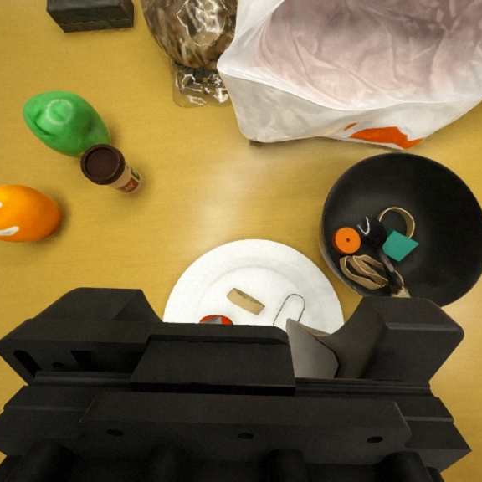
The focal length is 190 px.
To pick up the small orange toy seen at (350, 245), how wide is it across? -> about 3.6 cm
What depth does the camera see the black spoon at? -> about 25.9 cm
